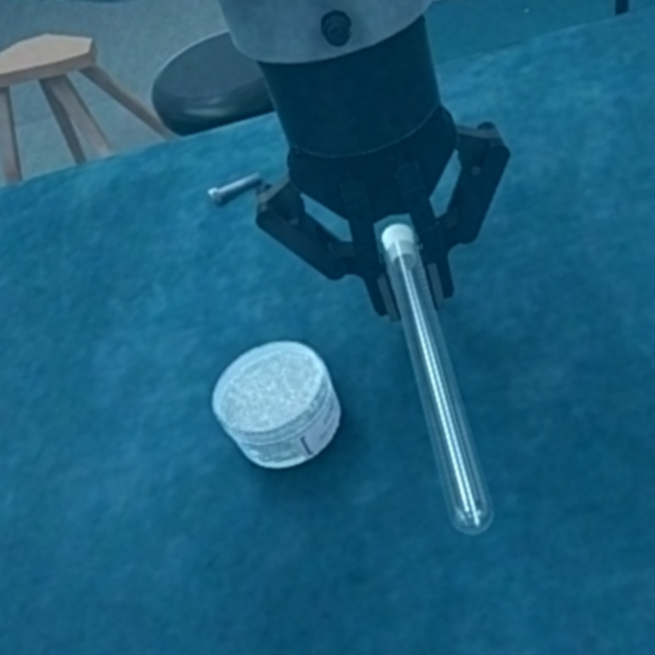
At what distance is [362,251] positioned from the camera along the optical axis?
1.286 feet

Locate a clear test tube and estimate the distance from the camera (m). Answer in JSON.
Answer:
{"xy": [464, 508], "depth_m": 0.322}

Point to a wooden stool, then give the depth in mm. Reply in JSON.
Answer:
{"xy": [39, 65], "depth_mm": 1773}

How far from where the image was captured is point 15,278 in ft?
1.985

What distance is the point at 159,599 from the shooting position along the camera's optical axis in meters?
0.375

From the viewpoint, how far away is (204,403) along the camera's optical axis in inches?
17.96

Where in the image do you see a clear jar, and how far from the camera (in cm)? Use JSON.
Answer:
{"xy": [320, 427], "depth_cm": 39.5}

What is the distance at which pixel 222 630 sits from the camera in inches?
13.93

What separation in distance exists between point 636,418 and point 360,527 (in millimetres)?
148

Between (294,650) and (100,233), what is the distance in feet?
1.281

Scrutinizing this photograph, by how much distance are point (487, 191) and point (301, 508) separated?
0.612ft

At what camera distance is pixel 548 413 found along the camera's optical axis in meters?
0.380

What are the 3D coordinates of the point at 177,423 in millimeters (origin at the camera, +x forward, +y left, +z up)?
(452, 86, -56)

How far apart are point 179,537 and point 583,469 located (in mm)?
208

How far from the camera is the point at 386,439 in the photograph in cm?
39.9

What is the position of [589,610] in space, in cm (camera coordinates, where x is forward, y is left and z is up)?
(30.7, -11.2, -12.0)

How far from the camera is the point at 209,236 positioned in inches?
22.54

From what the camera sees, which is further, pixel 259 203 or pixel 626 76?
pixel 626 76
